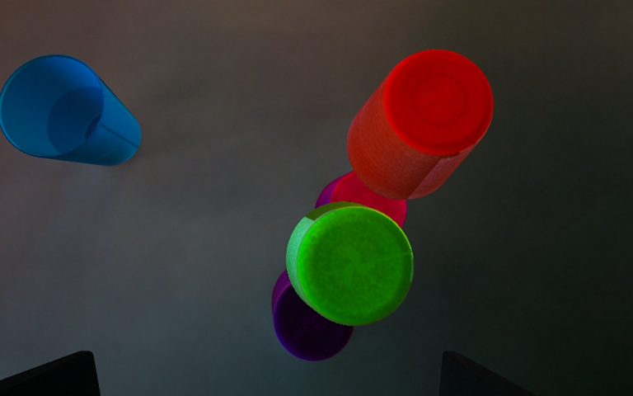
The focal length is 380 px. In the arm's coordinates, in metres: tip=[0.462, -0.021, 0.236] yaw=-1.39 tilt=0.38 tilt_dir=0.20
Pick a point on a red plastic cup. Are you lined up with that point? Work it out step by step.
Red plastic cup: at (401, 130)
Spot straight below the gripper: (299, 296)
Error right in the picture ≈ 0.051 m
Error up in the picture ≈ 0.083 m
Picture right, in the arm's axes = (cos(yaw), sin(yaw)) = (cos(-1.39), sin(-1.39)) = (0.180, -0.984)
Picture up, in the arm's axes = (-sin(yaw), cos(yaw)) = (0.984, 0.180)
Move = error right * picture right + error up * picture up = 0.051 * (0.180, -0.984) + 0.083 * (0.984, 0.180) = (0.091, -0.035) m
Target = tip + move = (0.462, -0.021) + (0.091, -0.035) = (0.553, -0.056) m
Length of the move = sqrt(0.091^2 + (-0.035)^2) = 0.097 m
Lined up (within 0.02 m)? 0.097 >= 0.02, so no
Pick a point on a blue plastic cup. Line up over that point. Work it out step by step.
Blue plastic cup: at (31, 102)
Spot straight below the gripper: (299, 296)
Error right in the picture ≈ -0.206 m
Error up in the picture ≈ 0.139 m
Picture right, in the arm's axes = (cos(yaw), sin(yaw)) = (cos(-1.39), sin(-1.39)) = (0.180, -0.984)
Picture up, in the arm's axes = (-sin(yaw), cos(yaw)) = (0.984, 0.180)
Move = error right * picture right + error up * picture up = -0.206 * (0.180, -0.984) + 0.139 * (0.984, 0.180) = (0.100, 0.228) m
Target = tip + move = (0.462, -0.021) + (0.100, 0.228) = (0.562, 0.207) m
Length of the move = sqrt(0.100^2 + 0.228^2) = 0.249 m
Already lined up (within 0.02 m)? 0.249 >= 0.02, so no
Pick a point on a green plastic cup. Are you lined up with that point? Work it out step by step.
Green plastic cup: at (365, 244)
Spot straight below the gripper: (299, 296)
Error right in the picture ≈ 0.033 m
Error up in the picture ≈ 0.032 m
Picture right, in the arm's axes = (cos(yaw), sin(yaw)) = (cos(-1.39), sin(-1.39)) = (0.180, -0.984)
Picture up, in the arm's axes = (-sin(yaw), cos(yaw)) = (0.984, 0.180)
Move = error right * picture right + error up * picture up = 0.033 * (0.180, -0.984) + 0.032 * (0.984, 0.180) = (0.037, -0.027) m
Target = tip + move = (0.462, -0.021) + (0.037, -0.027) = (0.499, -0.048) m
Length of the move = sqrt(0.037^2 + (-0.027)^2) = 0.046 m
Lined up (within 0.02 m)? 0.046 >= 0.02, so no
